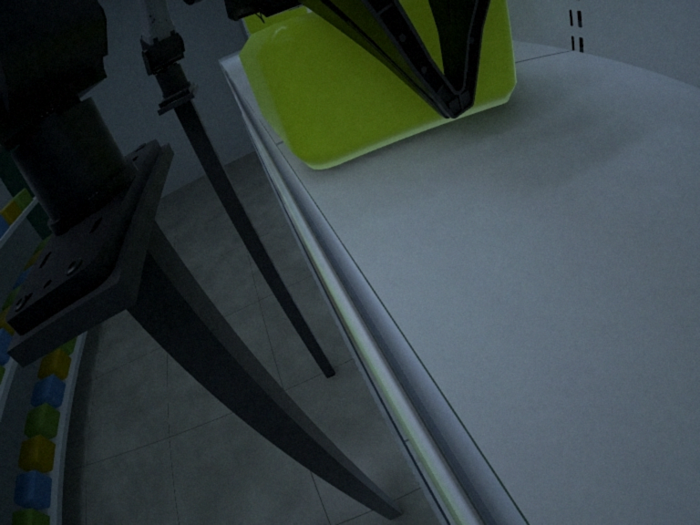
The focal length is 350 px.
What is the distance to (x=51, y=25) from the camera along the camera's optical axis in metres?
0.10

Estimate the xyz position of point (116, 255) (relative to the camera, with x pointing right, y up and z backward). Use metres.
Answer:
(-0.099, 0.003, -0.127)

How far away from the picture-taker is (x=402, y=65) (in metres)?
0.11

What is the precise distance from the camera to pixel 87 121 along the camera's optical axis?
14.6 centimetres

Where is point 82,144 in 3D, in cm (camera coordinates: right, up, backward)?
(-14.4, 6.4, -14.4)

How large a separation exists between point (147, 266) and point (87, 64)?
0.429 feet

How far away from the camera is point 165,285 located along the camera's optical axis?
0.21 meters

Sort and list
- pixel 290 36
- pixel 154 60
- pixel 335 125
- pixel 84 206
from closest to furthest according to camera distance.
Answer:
pixel 290 36, pixel 335 125, pixel 84 206, pixel 154 60

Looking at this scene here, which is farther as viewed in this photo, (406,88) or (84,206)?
(84,206)

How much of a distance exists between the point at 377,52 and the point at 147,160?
185mm

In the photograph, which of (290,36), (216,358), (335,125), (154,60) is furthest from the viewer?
(154,60)

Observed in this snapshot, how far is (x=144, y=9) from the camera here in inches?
18.20

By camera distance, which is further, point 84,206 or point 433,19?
point 84,206

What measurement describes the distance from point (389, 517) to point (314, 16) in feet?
3.72

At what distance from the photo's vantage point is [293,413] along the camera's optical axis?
1.198 ft

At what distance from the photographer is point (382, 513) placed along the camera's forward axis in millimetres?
783

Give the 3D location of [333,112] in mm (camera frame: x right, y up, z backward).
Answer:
(-7, 58, -129)

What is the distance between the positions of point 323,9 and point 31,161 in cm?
16.7

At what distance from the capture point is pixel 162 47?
1.790 ft

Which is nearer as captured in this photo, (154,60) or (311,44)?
(311,44)

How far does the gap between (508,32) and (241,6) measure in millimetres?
270

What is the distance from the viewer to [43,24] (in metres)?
0.09

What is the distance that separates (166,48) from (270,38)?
0.66 m
